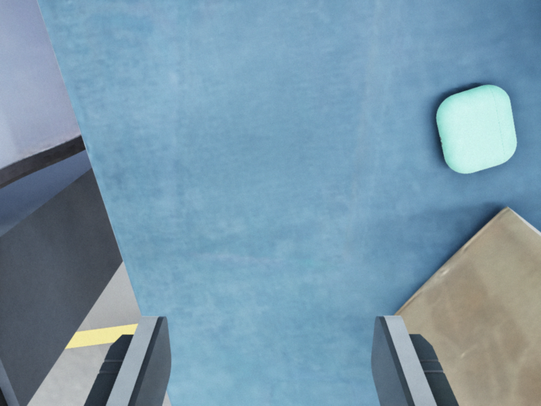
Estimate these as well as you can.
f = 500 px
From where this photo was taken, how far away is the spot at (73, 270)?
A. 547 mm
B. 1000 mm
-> A. 547 mm
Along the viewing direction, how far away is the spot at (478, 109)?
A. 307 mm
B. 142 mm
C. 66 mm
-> A. 307 mm
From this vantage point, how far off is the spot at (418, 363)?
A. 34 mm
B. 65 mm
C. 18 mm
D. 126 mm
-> D. 126 mm
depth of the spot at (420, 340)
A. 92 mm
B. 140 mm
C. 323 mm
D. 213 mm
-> B. 140 mm
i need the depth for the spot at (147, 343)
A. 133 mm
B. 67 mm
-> A. 133 mm
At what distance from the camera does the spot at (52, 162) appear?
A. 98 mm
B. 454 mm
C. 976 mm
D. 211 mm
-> B. 454 mm
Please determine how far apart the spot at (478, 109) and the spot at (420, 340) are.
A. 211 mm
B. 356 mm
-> A. 211 mm
